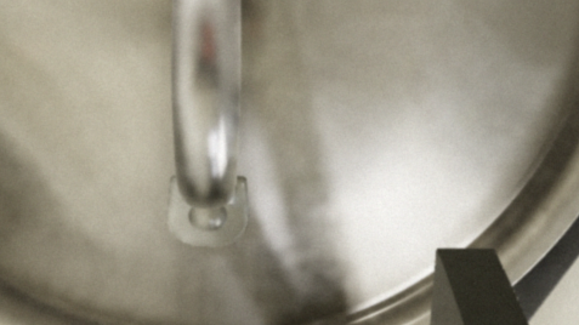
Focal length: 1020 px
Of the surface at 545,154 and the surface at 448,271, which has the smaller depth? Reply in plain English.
Closer: the surface at 448,271
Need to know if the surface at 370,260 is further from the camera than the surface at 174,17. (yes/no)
Yes.
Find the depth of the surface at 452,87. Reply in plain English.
Its depth is about 228 millimeters.
